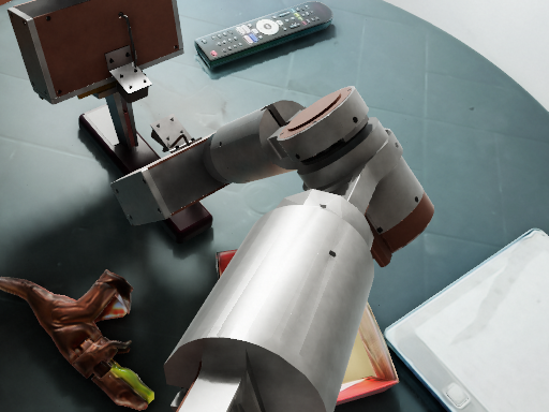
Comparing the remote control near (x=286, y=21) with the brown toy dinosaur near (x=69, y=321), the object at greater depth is the remote control.
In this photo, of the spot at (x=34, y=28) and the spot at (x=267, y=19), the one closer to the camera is the spot at (x=34, y=28).
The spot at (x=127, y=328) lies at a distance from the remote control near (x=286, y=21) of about 0.494 m.
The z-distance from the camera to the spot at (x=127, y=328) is 0.597 m.
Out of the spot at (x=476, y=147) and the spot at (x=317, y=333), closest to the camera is the spot at (x=317, y=333).
